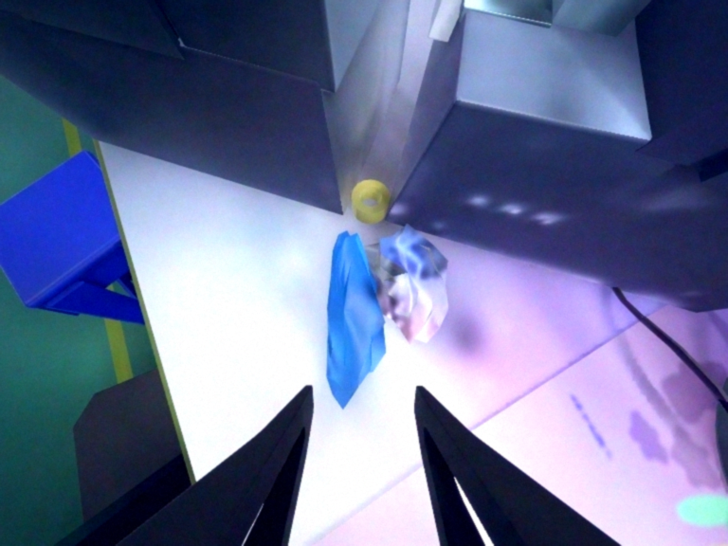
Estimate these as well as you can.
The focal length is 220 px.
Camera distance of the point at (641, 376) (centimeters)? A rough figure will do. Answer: 13 centimeters.
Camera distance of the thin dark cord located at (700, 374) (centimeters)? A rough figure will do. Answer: 10 centimeters.
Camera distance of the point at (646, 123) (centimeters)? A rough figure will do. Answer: 6 centimeters.
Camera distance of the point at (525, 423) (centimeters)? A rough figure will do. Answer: 12 centimeters.
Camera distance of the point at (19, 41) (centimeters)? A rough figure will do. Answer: 9 centimeters.
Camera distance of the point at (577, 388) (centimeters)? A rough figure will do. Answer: 12 centimeters.
